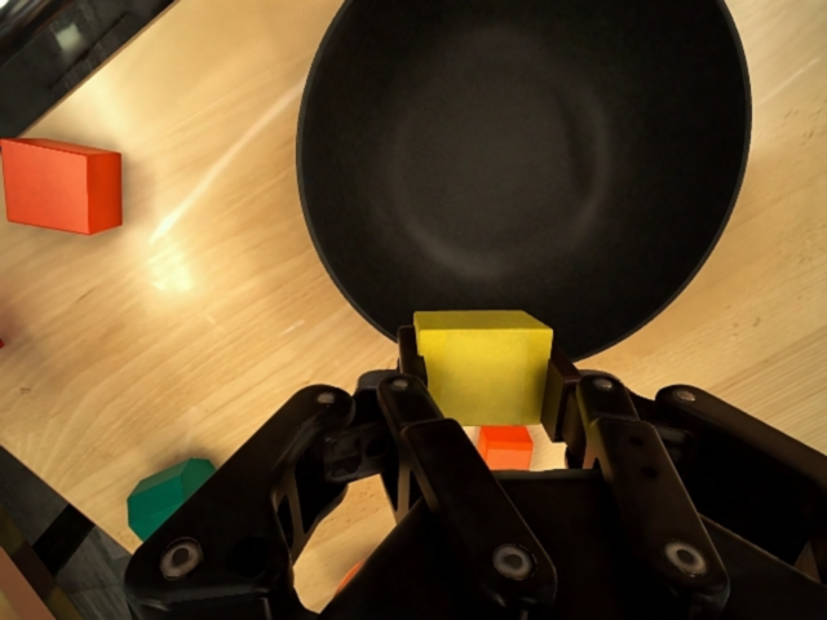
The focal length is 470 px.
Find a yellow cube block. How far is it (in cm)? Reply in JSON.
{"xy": [472, 385], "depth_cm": 14.2}
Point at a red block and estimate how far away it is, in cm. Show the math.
Location: (71, 172)
Edge pixels: (61, 142), (61, 231)
Apparent size = 231 - 142 = 89 px
True size ≈ 4.1 cm
Depth = focal length * true size / apparent size = 470 * 4.1 / 89 = 21.7 cm
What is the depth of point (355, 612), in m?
0.065
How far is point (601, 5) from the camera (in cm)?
19.1
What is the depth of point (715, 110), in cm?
18.5
